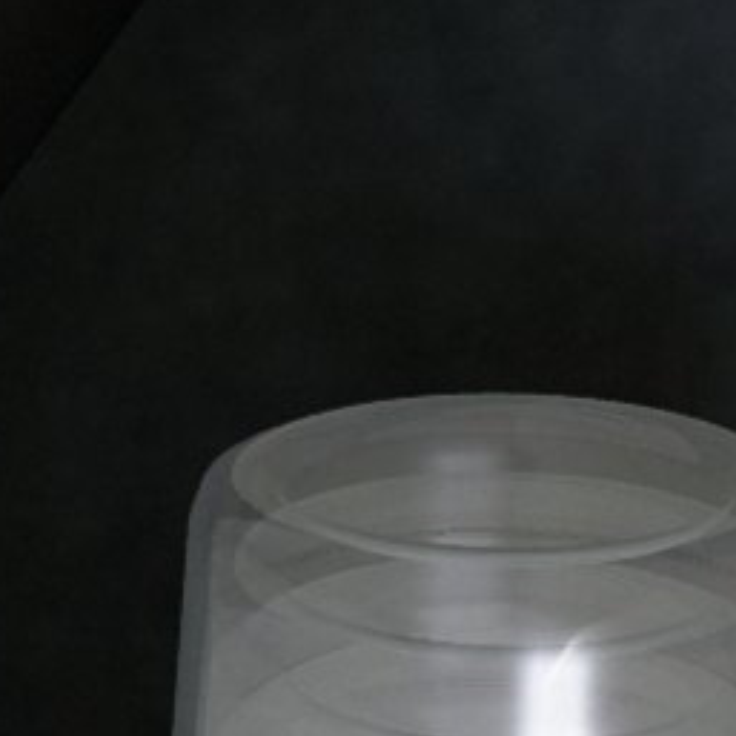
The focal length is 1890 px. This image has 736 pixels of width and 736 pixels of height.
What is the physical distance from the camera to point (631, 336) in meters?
0.178

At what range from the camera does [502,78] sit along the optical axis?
16.7cm

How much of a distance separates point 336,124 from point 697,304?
0.124 ft

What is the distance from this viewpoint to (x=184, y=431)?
7.42 inches

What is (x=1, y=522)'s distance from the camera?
195 mm

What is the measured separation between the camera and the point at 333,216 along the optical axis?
0.176 metres

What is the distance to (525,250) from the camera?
17.4 cm

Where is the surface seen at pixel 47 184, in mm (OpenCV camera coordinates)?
(-30, -17, 177)

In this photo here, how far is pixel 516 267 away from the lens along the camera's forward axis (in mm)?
175

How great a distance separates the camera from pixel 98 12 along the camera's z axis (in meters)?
0.176

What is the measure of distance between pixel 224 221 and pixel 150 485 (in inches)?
1.18

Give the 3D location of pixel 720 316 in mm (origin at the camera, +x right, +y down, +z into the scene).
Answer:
(33, -5, 177)

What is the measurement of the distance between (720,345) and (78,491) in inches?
2.59

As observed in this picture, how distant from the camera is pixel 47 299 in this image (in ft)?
0.602

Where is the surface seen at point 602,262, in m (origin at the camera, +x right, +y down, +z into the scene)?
(0.022, -0.010, 0.175)
